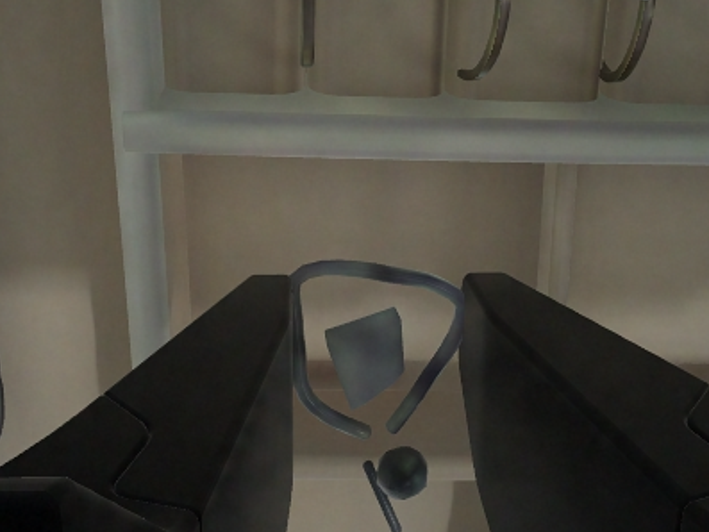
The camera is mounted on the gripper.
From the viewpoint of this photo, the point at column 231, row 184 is 14 cm away.
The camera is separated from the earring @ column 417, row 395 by 11 cm.
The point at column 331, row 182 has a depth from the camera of 14 cm.
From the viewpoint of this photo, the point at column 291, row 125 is 12 cm away.
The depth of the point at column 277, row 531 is 9 cm.
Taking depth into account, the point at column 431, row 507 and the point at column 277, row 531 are 7 cm apart.
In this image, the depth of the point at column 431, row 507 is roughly 16 cm.
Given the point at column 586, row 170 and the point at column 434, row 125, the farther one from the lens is the point at column 586, row 170.
